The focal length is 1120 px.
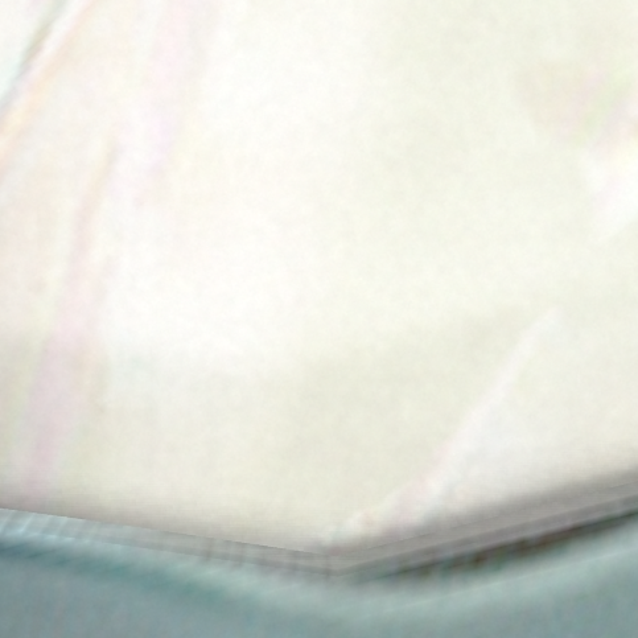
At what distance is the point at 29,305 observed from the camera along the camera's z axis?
0.225ft

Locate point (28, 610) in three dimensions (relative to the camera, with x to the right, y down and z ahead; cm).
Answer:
(-1.6, 1.6, 6.3)

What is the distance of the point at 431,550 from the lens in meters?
0.063

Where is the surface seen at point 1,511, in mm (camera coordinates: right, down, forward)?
(-18, 11, 65)

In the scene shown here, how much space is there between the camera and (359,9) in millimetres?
66

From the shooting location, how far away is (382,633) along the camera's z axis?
6.3cm

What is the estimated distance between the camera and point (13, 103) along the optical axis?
66mm

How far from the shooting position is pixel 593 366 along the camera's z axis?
0.070 m

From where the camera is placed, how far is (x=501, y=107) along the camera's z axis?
67 mm

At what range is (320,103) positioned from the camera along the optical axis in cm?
6.7

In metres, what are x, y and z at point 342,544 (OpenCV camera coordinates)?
(0.001, 0.014, 0.071)

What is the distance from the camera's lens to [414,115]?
6.7 centimetres
